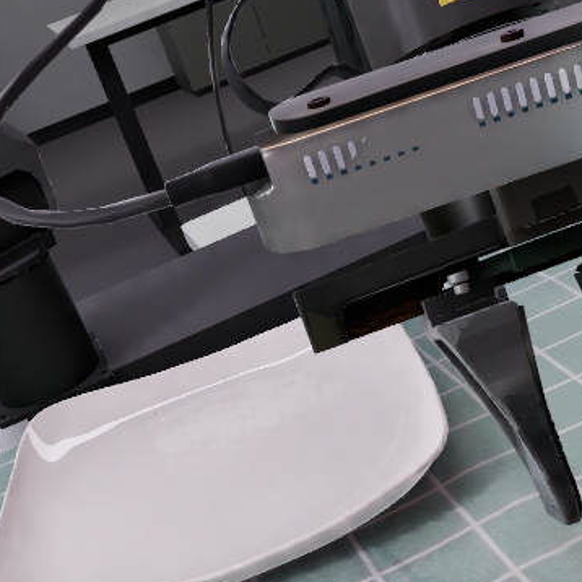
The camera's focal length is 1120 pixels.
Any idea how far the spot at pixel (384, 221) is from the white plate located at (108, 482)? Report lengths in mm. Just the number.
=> 399
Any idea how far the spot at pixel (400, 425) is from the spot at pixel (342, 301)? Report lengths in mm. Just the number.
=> 248
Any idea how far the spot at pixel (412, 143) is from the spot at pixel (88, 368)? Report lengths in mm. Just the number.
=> 525
